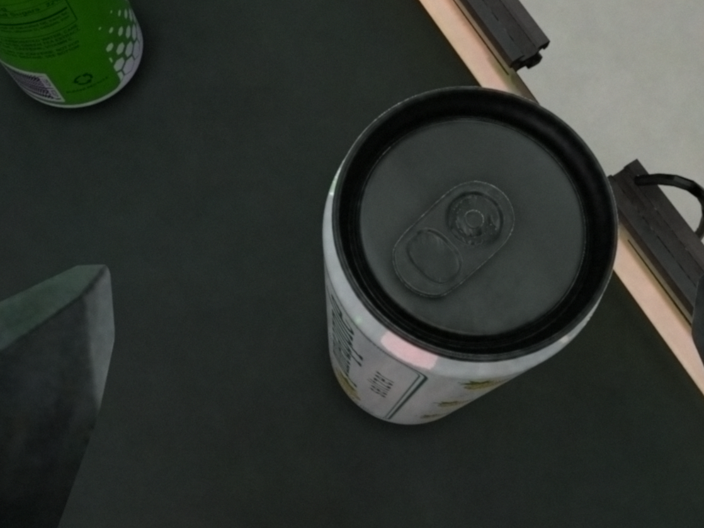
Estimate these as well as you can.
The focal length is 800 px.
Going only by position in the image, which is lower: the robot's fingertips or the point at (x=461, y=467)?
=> the point at (x=461, y=467)
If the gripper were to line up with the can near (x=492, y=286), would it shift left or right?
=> right
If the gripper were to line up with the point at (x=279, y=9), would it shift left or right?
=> left
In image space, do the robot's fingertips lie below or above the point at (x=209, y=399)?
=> above
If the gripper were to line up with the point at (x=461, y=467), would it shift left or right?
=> right
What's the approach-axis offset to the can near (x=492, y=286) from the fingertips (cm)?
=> 3.1 centimetres
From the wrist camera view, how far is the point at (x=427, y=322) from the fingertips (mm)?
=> 34 millimetres
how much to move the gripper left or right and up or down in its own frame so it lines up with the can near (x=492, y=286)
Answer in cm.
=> right 1.8 centimetres and down 1.5 centimetres
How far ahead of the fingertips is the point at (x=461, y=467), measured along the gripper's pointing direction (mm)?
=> 125 millimetres
